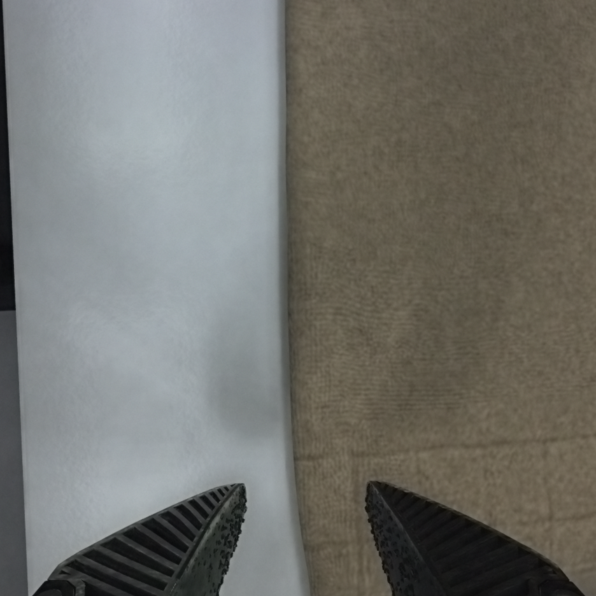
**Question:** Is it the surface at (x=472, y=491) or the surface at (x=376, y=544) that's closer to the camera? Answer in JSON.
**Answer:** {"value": "surface at (x=376, y=544)"}

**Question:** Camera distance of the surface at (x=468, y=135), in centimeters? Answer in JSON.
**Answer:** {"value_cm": 13.3}

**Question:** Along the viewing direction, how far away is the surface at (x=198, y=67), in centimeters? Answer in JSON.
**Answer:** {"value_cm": 12.5}

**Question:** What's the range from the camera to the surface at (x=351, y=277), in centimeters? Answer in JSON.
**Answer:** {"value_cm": 12.8}

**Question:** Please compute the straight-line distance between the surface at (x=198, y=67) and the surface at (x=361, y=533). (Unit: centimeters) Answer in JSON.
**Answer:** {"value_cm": 19.5}

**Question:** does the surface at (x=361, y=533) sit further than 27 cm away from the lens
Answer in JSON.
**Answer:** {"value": false}

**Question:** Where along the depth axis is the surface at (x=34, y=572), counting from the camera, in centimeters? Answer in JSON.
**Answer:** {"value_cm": 12.3}

